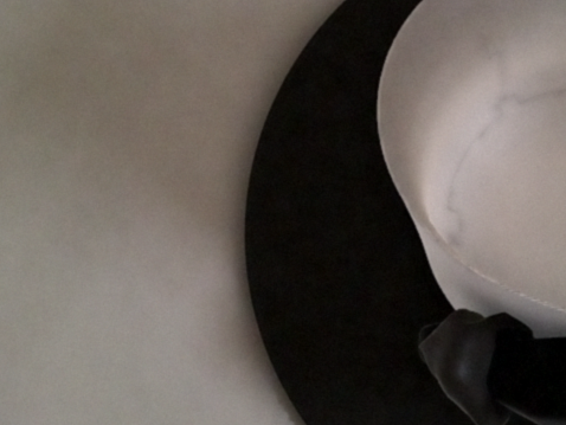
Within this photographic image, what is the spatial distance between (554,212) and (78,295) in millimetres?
90

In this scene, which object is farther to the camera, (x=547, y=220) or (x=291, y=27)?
(x=291, y=27)

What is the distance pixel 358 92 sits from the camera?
37.7 cm

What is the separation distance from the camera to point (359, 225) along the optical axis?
373 millimetres

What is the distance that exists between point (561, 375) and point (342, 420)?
6.9 centimetres

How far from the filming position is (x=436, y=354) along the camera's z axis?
317 millimetres

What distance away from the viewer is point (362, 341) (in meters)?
0.368

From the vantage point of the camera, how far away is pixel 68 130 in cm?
38.8

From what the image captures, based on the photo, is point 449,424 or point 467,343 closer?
point 467,343

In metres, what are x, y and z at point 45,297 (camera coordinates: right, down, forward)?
(-0.044, 0.016, 0.382)

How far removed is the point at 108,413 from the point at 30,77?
6.6 cm

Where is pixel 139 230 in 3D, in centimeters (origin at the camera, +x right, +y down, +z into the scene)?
(-2.7, 0.3, 38.2)

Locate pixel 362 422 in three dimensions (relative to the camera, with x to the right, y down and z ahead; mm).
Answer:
(14, 37, 365)

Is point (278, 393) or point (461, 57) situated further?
point (278, 393)

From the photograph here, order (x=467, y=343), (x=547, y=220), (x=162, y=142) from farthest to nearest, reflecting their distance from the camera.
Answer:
(x=162, y=142)
(x=547, y=220)
(x=467, y=343)

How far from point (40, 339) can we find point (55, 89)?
4.8 cm

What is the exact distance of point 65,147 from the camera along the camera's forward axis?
38.7 centimetres

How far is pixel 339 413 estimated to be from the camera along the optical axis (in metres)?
0.366

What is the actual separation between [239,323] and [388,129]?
0.077 meters

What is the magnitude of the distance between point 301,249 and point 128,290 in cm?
3.4

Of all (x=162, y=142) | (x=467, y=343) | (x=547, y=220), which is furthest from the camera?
(x=162, y=142)

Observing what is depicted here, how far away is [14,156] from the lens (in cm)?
38.8

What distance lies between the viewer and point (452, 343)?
1.027 feet
